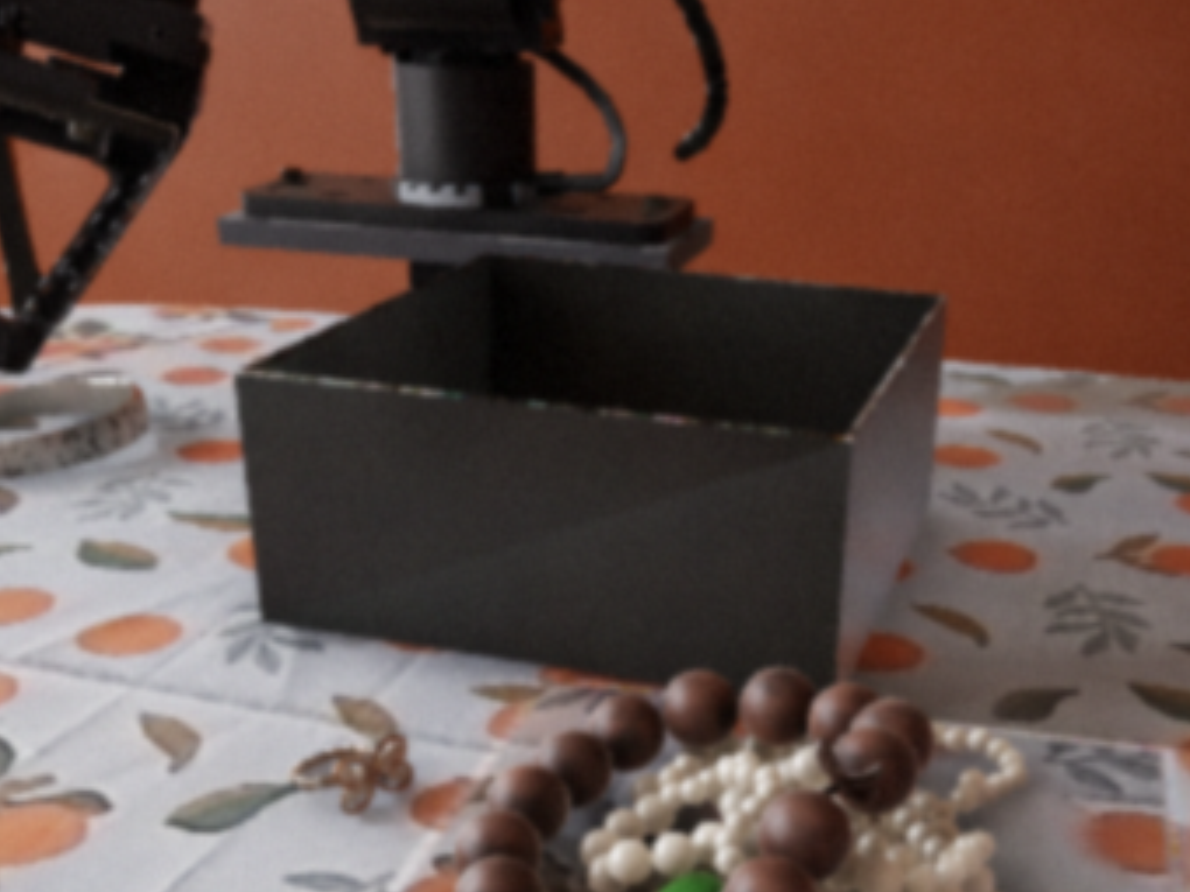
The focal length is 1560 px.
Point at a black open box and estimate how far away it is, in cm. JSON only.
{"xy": [456, 414], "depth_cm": 31.3}
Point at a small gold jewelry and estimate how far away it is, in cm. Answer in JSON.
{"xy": [351, 774], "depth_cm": 27.7}
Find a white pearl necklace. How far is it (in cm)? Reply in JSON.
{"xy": [981, 785], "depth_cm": 27.9}
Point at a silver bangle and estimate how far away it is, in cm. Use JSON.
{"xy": [71, 400], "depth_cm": 48.7}
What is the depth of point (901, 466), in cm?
36.4
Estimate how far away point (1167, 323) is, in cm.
91.9
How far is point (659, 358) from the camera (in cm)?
43.3
